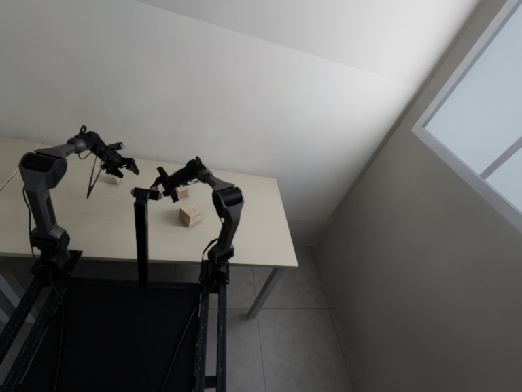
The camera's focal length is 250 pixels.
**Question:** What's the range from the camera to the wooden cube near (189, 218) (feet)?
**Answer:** 4.1

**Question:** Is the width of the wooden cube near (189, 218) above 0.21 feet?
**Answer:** yes

